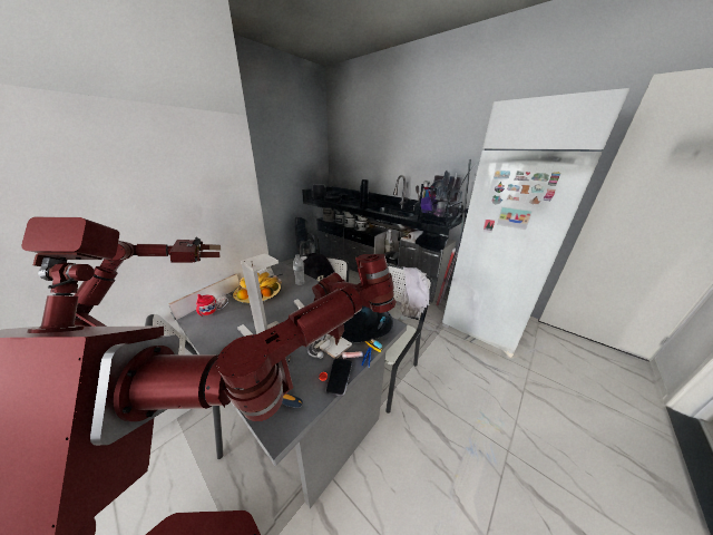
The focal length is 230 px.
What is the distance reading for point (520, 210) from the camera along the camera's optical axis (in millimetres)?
1635

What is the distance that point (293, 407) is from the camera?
835 mm

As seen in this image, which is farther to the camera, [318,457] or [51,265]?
[318,457]

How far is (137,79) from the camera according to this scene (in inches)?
37.67

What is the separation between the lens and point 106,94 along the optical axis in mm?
908

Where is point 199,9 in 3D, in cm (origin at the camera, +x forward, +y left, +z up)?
(103.1, 69.6, 114.7)

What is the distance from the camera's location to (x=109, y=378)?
372mm

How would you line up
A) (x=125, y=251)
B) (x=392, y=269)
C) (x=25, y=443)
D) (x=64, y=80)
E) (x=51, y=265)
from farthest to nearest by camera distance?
(x=392, y=269), (x=64, y=80), (x=125, y=251), (x=51, y=265), (x=25, y=443)

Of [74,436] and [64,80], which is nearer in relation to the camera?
[74,436]

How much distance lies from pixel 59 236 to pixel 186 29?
1156mm

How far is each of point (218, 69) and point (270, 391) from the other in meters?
1.495

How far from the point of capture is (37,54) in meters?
0.775

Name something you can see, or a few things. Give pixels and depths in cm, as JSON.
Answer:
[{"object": "black phone", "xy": [343, 370], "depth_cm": 96.9}]

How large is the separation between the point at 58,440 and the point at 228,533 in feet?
3.129

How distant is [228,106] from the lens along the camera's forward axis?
122.0 centimetres

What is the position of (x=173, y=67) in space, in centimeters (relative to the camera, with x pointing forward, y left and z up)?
(102.3, 80.9, 88.2)

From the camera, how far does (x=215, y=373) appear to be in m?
0.416

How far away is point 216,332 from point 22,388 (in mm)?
842
